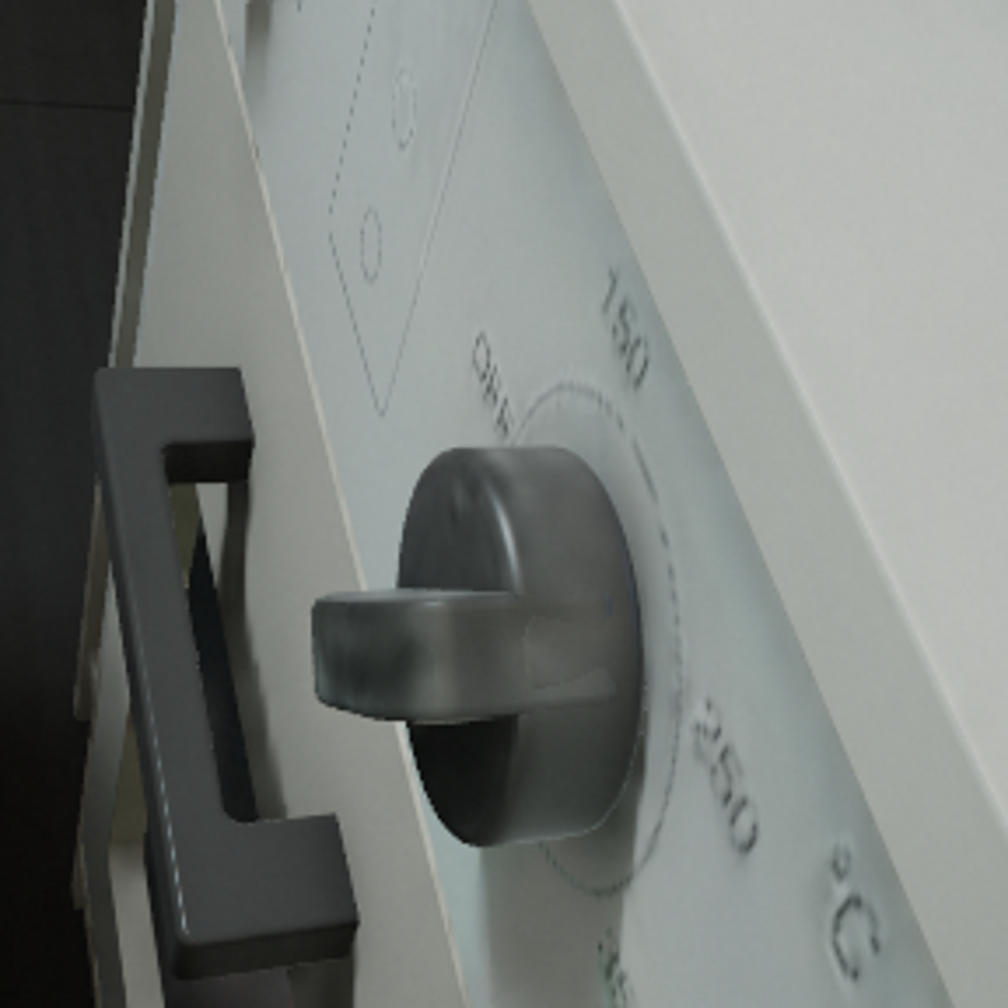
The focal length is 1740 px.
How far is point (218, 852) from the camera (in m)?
0.264
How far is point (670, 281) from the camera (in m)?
0.130
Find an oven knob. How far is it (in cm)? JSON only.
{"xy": [547, 722], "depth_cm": 15.8}
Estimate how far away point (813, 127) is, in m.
0.134
